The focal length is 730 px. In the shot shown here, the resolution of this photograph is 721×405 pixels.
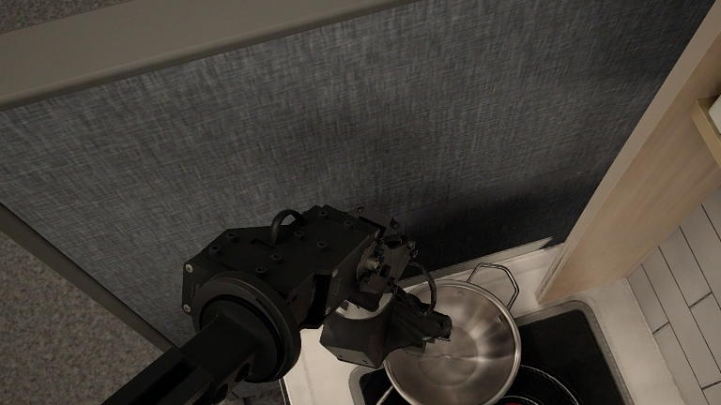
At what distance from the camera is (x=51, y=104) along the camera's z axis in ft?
1.224

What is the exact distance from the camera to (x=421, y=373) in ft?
1.774

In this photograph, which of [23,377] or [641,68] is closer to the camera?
[641,68]

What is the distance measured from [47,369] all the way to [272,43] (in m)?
1.013

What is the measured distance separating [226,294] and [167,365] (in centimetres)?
3.9

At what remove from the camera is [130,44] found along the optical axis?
0.368 meters

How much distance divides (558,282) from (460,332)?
0.278 feet

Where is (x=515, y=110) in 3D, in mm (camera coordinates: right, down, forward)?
(114, -68, 533)

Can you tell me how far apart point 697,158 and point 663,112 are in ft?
0.238

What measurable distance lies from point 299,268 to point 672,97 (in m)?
0.169

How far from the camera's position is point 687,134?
0.331 meters

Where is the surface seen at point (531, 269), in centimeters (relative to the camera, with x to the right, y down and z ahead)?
(13.6, 5.3, 57.6)

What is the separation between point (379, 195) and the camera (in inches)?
23.62

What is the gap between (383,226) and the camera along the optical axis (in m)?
0.386

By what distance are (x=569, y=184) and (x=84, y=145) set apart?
46.8 centimetres

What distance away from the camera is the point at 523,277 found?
57.4cm

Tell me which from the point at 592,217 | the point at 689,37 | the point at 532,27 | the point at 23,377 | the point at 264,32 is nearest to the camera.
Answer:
the point at 264,32

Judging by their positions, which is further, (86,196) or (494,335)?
(494,335)

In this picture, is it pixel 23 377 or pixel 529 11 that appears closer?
pixel 529 11

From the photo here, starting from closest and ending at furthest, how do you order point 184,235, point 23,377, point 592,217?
1. point 592,217
2. point 184,235
3. point 23,377

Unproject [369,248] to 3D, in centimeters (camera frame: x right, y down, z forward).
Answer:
(0.4, 2.2, 34.5)

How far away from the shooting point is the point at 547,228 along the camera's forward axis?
0.821 meters

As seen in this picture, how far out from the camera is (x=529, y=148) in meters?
0.603
